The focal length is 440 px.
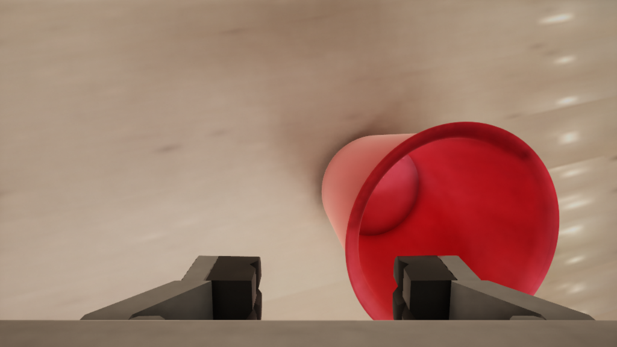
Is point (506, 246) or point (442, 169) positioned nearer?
point (506, 246)

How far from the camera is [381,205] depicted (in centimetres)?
22.2

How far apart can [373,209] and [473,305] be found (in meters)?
0.137

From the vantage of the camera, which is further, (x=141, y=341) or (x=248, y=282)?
(x=248, y=282)

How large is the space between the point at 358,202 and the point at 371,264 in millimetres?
64

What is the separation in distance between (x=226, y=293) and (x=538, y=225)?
11.6 cm

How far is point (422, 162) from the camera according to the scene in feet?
0.699

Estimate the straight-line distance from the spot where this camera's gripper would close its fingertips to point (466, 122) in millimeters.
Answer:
67

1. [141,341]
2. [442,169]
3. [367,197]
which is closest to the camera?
[141,341]

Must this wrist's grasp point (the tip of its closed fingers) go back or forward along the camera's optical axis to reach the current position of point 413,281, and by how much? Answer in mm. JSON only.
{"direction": "back", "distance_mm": 20}

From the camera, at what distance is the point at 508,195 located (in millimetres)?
163

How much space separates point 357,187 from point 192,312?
0.258 ft

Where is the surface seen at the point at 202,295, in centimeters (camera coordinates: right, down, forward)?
(-2.1, 2.4, 8.7)

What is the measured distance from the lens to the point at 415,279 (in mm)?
90

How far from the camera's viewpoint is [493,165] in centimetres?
16.1

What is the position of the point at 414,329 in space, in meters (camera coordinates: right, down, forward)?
(0.013, 0.019, 0.053)

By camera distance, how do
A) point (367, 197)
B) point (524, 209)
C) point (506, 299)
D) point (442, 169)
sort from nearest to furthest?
1. point (506, 299)
2. point (367, 197)
3. point (524, 209)
4. point (442, 169)

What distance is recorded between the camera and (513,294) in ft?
0.265

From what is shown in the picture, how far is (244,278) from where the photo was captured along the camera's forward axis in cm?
9.1

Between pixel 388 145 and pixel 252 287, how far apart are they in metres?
0.083

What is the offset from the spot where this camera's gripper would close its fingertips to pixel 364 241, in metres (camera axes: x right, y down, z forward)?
(0.023, 0.006, 0.106)

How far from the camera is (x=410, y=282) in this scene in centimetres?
9.0

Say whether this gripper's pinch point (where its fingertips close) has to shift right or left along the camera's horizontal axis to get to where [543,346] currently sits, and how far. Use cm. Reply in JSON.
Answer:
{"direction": "right", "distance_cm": 2.1}

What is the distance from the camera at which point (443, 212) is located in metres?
0.204

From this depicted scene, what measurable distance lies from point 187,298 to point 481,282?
0.058m

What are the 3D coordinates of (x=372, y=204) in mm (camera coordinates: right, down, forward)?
(32, 16, 220)

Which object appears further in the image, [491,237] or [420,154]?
[420,154]
